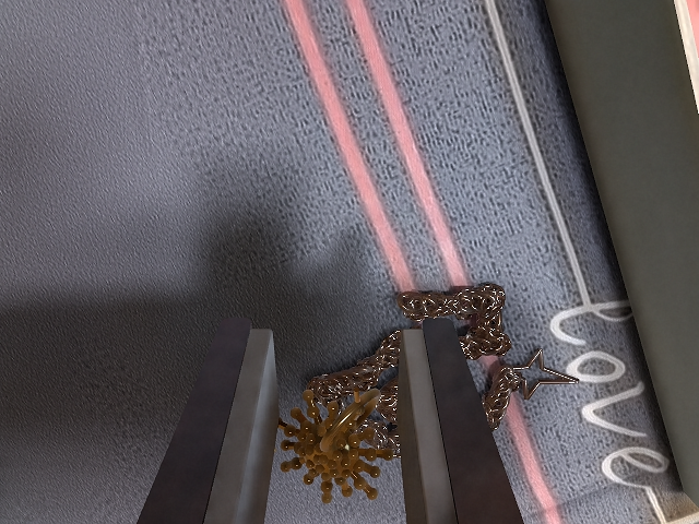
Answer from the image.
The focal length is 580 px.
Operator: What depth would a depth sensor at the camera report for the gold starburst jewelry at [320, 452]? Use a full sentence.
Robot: Relative to the camera, the gold starburst jewelry at [320, 452] sits at a depth of 9 centimeters.
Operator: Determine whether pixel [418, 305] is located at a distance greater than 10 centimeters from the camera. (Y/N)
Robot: Y
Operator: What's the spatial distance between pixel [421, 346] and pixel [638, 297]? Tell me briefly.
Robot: distance from pixel [421, 346] to pixel [638, 297] is roughly 11 centimeters
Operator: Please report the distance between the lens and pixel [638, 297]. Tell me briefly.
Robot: The range from the camera to pixel [638, 297] is 16 centimeters.
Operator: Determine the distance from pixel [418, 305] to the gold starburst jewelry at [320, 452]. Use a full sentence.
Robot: The segment joining pixel [418, 305] and the gold starburst jewelry at [320, 452] has a length of 8 centimeters.
